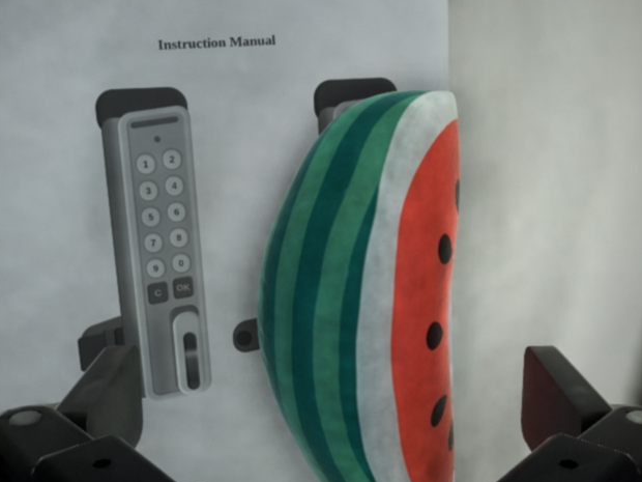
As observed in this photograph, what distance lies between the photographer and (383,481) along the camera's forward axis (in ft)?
0.667

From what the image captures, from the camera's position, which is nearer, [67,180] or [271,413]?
[67,180]

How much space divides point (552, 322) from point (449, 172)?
8.3 cm

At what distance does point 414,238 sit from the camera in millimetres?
189

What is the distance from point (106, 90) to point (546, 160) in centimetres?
14.2

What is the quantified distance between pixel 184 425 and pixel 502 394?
110 mm

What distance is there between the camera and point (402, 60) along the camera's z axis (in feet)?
0.738

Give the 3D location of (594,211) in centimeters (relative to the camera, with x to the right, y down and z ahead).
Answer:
(9.4, -1.0, 24.8)

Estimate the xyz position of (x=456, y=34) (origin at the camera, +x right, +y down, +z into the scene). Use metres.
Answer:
(0.043, -0.065, 0.230)

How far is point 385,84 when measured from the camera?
0.740ft

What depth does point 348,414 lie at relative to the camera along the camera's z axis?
192 mm

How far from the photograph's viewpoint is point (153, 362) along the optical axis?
229 millimetres

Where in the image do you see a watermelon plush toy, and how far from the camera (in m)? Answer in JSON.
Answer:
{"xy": [382, 227], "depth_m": 0.185}

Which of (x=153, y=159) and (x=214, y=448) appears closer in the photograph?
(x=153, y=159)

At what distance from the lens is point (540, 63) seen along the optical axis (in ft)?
0.773

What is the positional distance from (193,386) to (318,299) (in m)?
0.068

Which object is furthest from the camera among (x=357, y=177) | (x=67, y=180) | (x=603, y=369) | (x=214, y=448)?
(x=603, y=369)

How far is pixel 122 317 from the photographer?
0.737ft
